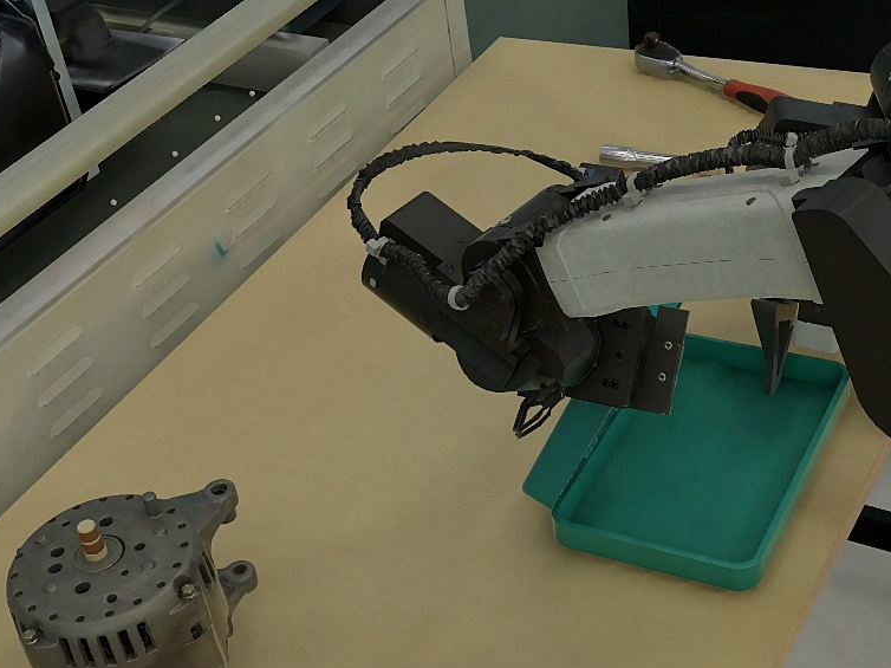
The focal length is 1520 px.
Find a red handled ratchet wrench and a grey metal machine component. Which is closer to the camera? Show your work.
Red handled ratchet wrench: pixel (652, 49), depth ≈ 168.3 cm
Grey metal machine component: pixel (161, 547), depth ≈ 98.5 cm
Comparison: 98.5 < 168.3
Closer: grey metal machine component
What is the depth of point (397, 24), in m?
1.685
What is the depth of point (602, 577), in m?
1.112
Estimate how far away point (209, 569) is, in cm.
100.6
